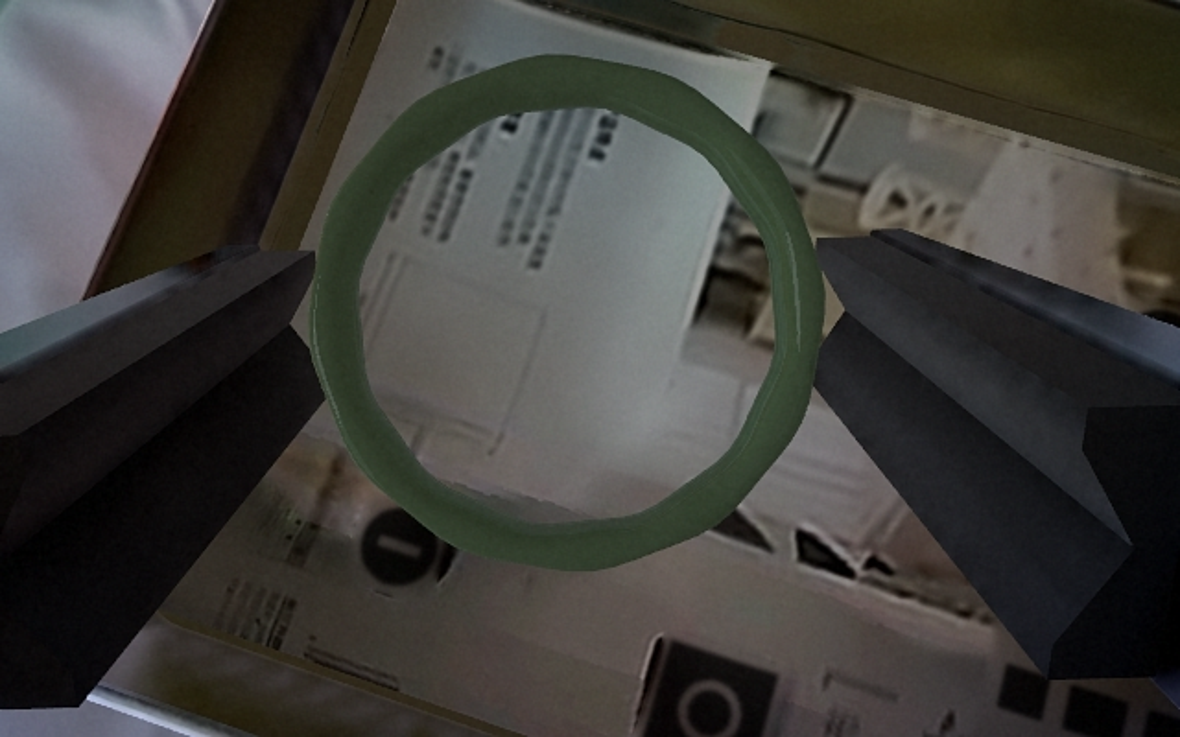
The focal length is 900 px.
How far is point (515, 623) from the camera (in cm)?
16.5
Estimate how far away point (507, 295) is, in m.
0.176
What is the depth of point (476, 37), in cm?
18.6
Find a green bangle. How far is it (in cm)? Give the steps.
Position in the image: (611, 548)
Edges: (476, 73), (656, 551)
Size in pixels = sqrt((656 - 476)^2 + (551 - 73)^2) = 511 px
Real size ≈ 6.7 cm
Distance = focal length * real size / size in pixels = 900 * 6.7 / 511 = 11.8 cm
